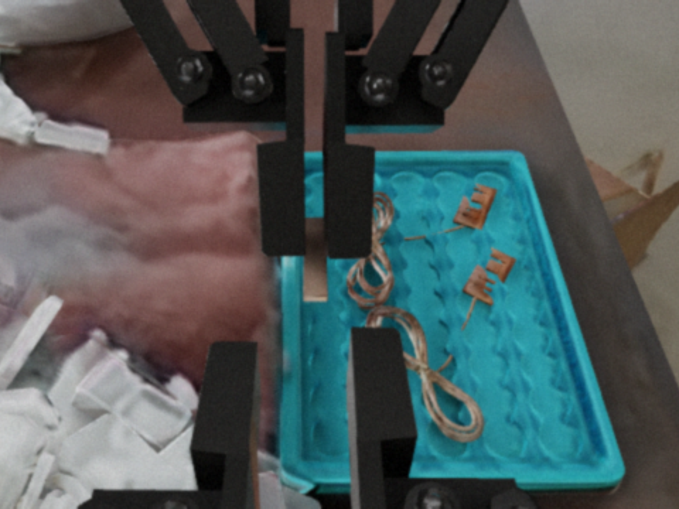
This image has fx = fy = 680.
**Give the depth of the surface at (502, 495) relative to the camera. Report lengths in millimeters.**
83 mm

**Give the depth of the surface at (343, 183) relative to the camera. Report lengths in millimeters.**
114 mm

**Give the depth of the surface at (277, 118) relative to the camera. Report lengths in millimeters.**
115 mm

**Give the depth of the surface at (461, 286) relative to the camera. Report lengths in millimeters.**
225 mm

